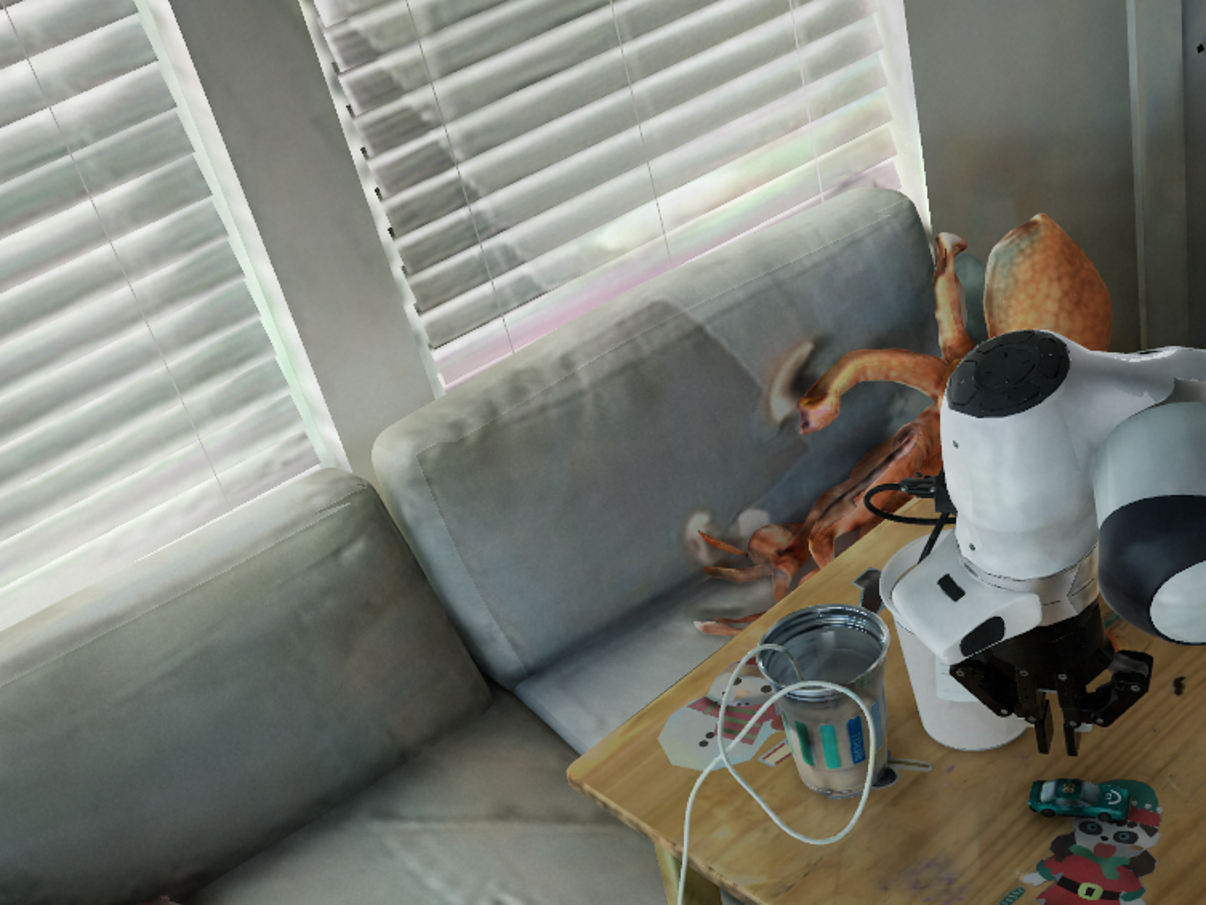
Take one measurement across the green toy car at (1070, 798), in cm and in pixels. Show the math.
True span ≈ 7.0 cm
Edge pixels: (1030, 795), (1130, 803)
Span in pixels = sqrt((1130 - 1030)^2 + (803 - 795)^2) = 100 px
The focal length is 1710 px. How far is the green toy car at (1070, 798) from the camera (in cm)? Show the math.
Depth = focal length * true span / span in pixels = 1710 * 7.0 / 100 = 119.7 cm
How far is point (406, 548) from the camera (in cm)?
218.5
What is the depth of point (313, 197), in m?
2.13
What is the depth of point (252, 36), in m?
2.00
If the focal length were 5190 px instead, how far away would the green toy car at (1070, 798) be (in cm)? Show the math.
Depth = focal length * true span / span in pixels = 5190 * 7.0 / 100 = 363.3 cm
